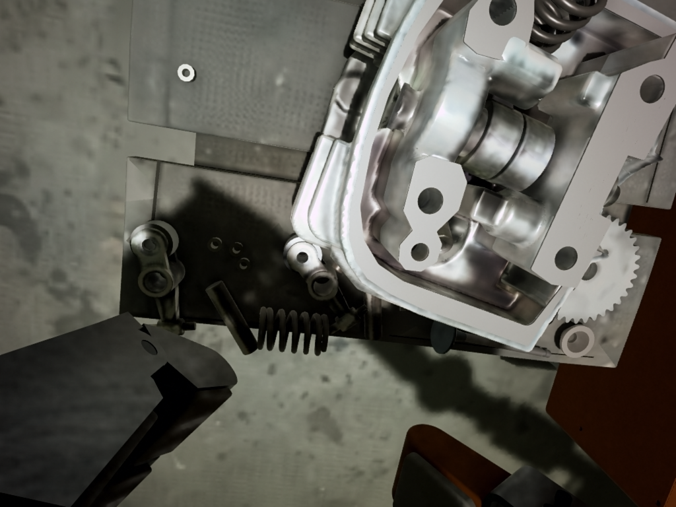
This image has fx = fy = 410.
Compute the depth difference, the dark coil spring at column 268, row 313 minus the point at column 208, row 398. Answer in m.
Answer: ~0.103 meters.
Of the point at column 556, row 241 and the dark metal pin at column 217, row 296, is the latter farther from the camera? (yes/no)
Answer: Yes.
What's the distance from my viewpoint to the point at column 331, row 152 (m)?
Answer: ~0.154 meters.
